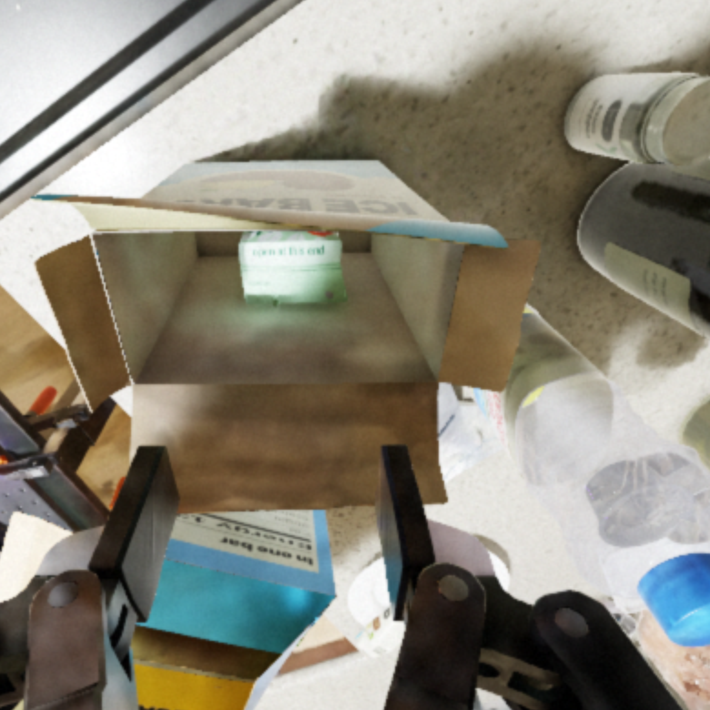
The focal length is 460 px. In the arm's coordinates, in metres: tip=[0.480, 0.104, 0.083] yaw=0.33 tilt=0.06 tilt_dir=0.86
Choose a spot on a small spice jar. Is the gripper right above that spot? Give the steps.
Small spice jar: pixel (610, 108)
Where the gripper would land: (279, 264)
Offset right in the image: about 0.206 m
Offset up in the image: about 0.073 m
Image right, in the arm's axes = (cos(yaw), sin(yaw)) = (cos(0.33), sin(0.33)) = (0.946, 0.324)
Image up, in the arm's axes = (-sin(yaw), cos(yaw)) = (-0.324, 0.946)
Move = offset right * image right + offset up * image up = 0.206 * (0.946, 0.324) + 0.073 * (-0.324, 0.946) = (0.171, 0.136) m
Target = tip + move = (0.480, 0.104) + (0.171, 0.136) = (0.651, 0.240) m
Length of the move = sqrt(0.171^2 + 0.136^2) = 0.218 m
Lined up (within 0.02 m)? 0.218 >= 0.02, so no
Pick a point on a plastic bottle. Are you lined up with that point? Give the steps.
Plastic bottle: pixel (592, 483)
Where the gripper would land: (279, 264)
Offset right in the image: about 0.163 m
Offset up in the image: about -0.088 m
Image right, in the arm's axes = (cos(yaw), sin(yaw)) = (cos(0.33), sin(0.33)) = (0.946, 0.324)
Image up, in the arm's axes = (-sin(yaw), cos(yaw)) = (-0.324, 0.946)
Move = offset right * image right + offset up * image up = 0.163 * (0.946, 0.324) + (-0.088) * (-0.324, 0.946) = (0.183, -0.030) m
Target = tip + move = (0.480, 0.104) + (0.183, -0.030) = (0.663, 0.074) m
Length of the move = sqrt(0.183^2 + (-0.030)^2) = 0.185 m
Lined up (within 0.02 m)? 0.185 >= 0.02, so no
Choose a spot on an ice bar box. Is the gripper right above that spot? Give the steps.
Ice bar box: pixel (297, 430)
Where the gripper would land: (279, 264)
Offset right in the image: about 0.007 m
Offset up in the image: about -0.038 m
Image right, in the arm's axes = (cos(yaw), sin(yaw)) = (cos(0.33), sin(0.33)) = (0.946, 0.324)
Image up, in the arm's axes = (-sin(yaw), cos(yaw)) = (-0.324, 0.946)
Move = offset right * image right + offset up * image up = 0.007 * (0.946, 0.324) + (-0.038) * (-0.324, 0.946) = (0.019, -0.034) m
Target = tip + move = (0.480, 0.104) + (0.019, -0.034) = (0.499, 0.070) m
Length of the move = sqrt(0.019^2 + (-0.034)^2) = 0.039 m
Lined up (within 0.02 m)? 0.039 >= 0.02, so no
